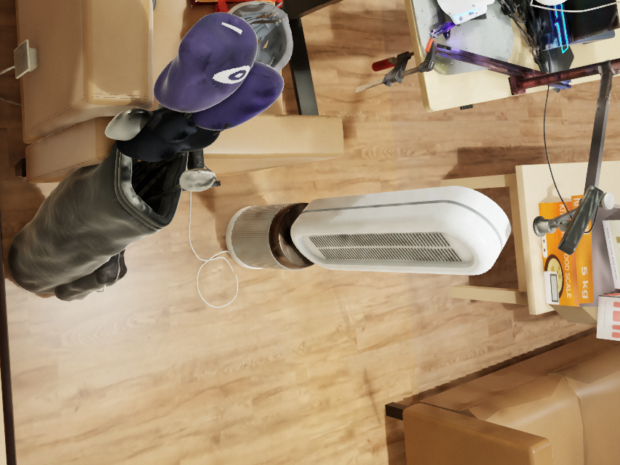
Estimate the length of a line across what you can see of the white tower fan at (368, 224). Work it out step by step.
Real size ~ 23.2 cm
Endpoints: (367, 271), (369, 193)
Apparent size = sqrt((369 - 367)**2 + (271 - 193)**2) = 78 px
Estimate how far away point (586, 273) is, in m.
2.522
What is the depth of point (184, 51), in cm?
110.6
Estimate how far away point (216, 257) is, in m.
2.316
